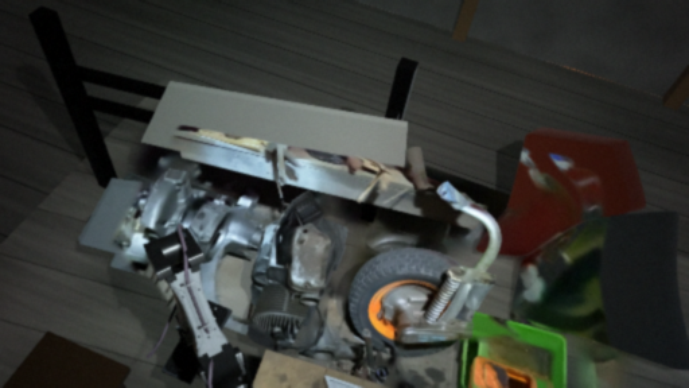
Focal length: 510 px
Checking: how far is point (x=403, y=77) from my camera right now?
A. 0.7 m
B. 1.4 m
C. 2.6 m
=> B. 1.4 m
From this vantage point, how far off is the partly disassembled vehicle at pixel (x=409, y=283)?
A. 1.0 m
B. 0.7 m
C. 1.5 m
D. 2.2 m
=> C. 1.5 m
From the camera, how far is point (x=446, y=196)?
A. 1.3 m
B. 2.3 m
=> A. 1.3 m
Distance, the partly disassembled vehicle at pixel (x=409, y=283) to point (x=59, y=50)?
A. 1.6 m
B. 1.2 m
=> B. 1.2 m
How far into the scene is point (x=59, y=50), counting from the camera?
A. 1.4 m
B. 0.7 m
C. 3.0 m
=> A. 1.4 m
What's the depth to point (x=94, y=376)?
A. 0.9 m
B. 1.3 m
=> B. 1.3 m
